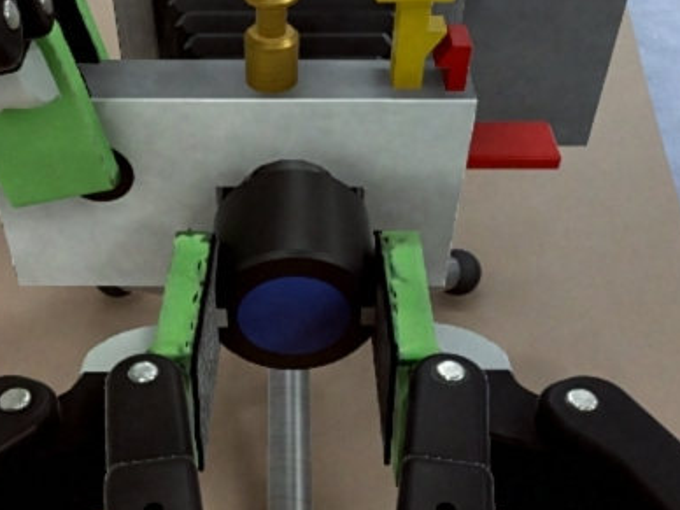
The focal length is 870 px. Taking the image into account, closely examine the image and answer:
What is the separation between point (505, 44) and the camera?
0.25m

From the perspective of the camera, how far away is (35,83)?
0.502 feet

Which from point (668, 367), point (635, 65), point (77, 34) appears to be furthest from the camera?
point (635, 65)

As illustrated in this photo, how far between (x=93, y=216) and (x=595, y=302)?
10.24 inches

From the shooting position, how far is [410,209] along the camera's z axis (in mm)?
198

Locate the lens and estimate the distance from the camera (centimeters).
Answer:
(295,291), 16.4 centimeters

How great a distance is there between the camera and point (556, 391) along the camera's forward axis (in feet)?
0.43

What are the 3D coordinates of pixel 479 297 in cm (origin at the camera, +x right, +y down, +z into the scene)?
(6.1, 1.9, 39.0)

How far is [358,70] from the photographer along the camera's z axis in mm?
185

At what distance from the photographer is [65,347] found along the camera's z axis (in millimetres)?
357

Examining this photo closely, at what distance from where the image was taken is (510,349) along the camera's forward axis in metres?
0.37

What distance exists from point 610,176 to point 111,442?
0.39 metres

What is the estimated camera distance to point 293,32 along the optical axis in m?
0.17

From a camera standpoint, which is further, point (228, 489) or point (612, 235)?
point (612, 235)

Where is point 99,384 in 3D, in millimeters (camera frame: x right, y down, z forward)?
(-38, 21, 136)

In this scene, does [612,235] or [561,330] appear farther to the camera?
[612,235]

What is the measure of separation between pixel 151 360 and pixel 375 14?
11.1 centimetres

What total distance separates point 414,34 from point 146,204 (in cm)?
6.9
